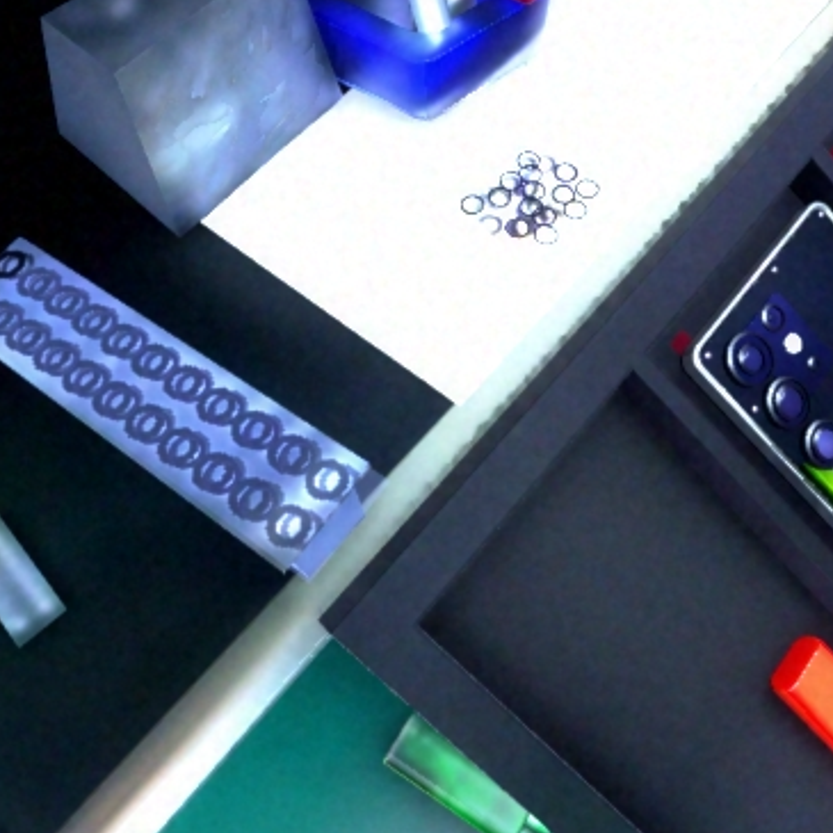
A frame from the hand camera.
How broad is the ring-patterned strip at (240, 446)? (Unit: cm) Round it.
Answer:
4 centimetres
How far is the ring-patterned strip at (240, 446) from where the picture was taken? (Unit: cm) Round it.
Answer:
23 centimetres
